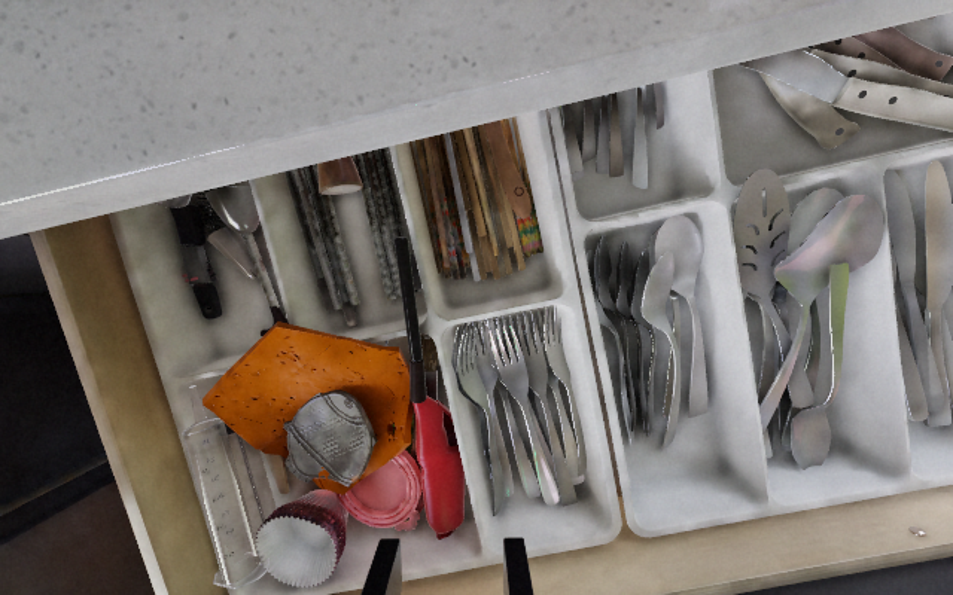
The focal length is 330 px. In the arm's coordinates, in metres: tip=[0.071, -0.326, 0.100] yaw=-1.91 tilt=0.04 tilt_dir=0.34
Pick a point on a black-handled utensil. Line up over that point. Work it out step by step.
Black-handled utensil: at (210, 299)
Where the gripper would land: (472, 381)
Error right in the image ~ -0.250 m
Error up in the image ~ 0.073 m
Image right, in the arm's axes = (cos(yaw), sin(yaw)) = (cos(-1.91), sin(-1.91)) = (-0.333, -0.943)
Image up, in the arm's axes = (-sin(yaw), cos(yaw)) = (0.943, -0.333)
Move = error right * image right + error up * image up = -0.250 * (-0.333, -0.943) + 0.073 * (0.943, -0.333) = (0.152, 0.211) m
Goal = tip + move = (0.071, -0.326) + (0.152, 0.211) = (0.223, -0.115) m
Length of the move = sqrt(0.152**2 + 0.211**2) = 0.260 m
Lined up before moving (within 0.02 m)? 0.260 >= 0.02, so no
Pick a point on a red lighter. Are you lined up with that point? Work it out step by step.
Red lighter: at (441, 438)
Where the gripper would land: (472, 381)
Error right in the image ~ -0.027 m
Error up in the image ~ -0.047 m
Image right, in the arm's axes = (cos(yaw), sin(yaw)) = (cos(-1.91), sin(-1.91)) = (-0.333, -0.943)
Image up, in the arm's axes = (-sin(yaw), cos(yaw)) = (0.943, -0.333)
Move = error right * image right + error up * image up = -0.027 * (-0.333, -0.943) + (-0.047) * (0.943, -0.333) = (-0.035, 0.041) m
Goal = tip + move = (0.071, -0.326) + (-0.035, 0.041) = (0.036, -0.285) m
Length of the move = sqrt((-0.035)**2 + 0.041**2) = 0.054 m
Lined up (within 0.02 m)? 0.054 >= 0.02, so no
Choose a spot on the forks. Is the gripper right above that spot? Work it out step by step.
Forks: at (565, 424)
Where the gripper would land: (472, 381)
Error right in the image ~ 0.087 m
Error up in the image ~ -0.043 m
Image right, in the arm's axes = (cos(yaw), sin(yaw)) = (cos(-1.91), sin(-1.91)) = (-0.333, -0.943)
Image up, in the arm's axes = (-sin(yaw), cos(yaw)) = (0.943, -0.333)
Move = error right * image right + error up * image up = 0.087 * (-0.333, -0.943) + (-0.043) * (0.943, -0.333) = (-0.070, -0.068) m
Goal = tip + move = (0.071, -0.326) + (-0.070, -0.068) = (0.001, -0.394) m
Length of the move = sqrt((-0.070)**2 + (-0.068)**2) = 0.098 m
Lined up (within 0.02 m)? 0.098 >= 0.02, so no
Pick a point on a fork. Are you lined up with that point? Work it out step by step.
Fork: at (517, 380)
Where the gripper would land: (472, 381)
Error right in the image ~ 0.040 m
Error up in the image ~ 0.003 m
Image right, in the arm's axes = (cos(yaw), sin(yaw)) = (cos(-1.91), sin(-1.91)) = (-0.333, -0.943)
Image up, in the arm's axes = (-sin(yaw), cos(yaw)) = (0.943, -0.333)
Move = error right * image right + error up * image up = 0.040 * (-0.333, -0.943) + 0.003 * (0.943, -0.333) = (-0.010, -0.039) m
Goal = tip + move = (0.071, -0.326) + (-0.010, -0.039) = (0.061, -0.365) m
Length of the move = sqrt((-0.010)**2 + (-0.039)**2) = 0.040 m
Lined up (within 0.02 m)? 0.040 >= 0.02, so no
